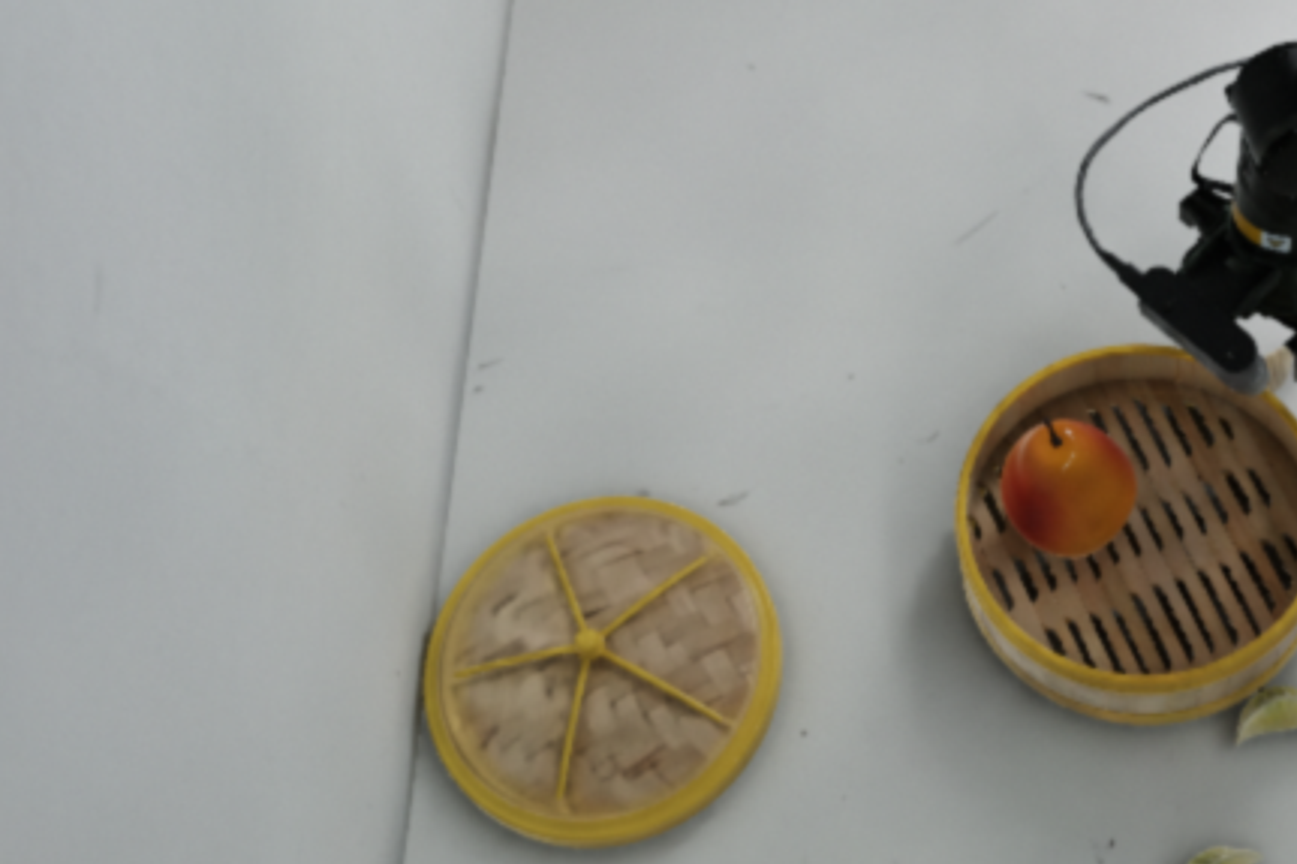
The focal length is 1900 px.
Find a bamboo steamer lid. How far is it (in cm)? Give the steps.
Position in the image: (603, 606)
Edge pixels: (475, 800), (734, 542)
Size in pixels = sqrt((734 - 475)^2 + (800 - 542)^2) = 366 px
Actual size ≈ 21.7 cm
Distance = focal length * actual size / size in pixels = 1900 * 21.7 / 366 = 112.7 cm
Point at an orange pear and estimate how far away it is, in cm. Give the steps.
Position in the image: (1084, 468)
Edge pixels: (1018, 439), (1114, 535)
Size in pixels = sqrt((1114 - 1018)^2 + (535 - 439)^2) = 136 px
Actual size ≈ 7.8 cm
Distance = focal length * actual size / size in pixels = 1900 * 7.8 / 136 = 109.0 cm
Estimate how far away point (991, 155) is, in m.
1.320
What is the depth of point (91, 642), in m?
0.789
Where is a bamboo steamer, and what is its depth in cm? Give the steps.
Position in the image: (1190, 693)
Edge pixels: (1143, 343), (1143, 725)
Size in pixels = 725 - 343 = 382 px
Actual size ≈ 22.9 cm
Distance = focal length * actual size / size in pixels = 1900 * 22.9 / 382 = 113.9 cm
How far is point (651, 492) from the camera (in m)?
1.224
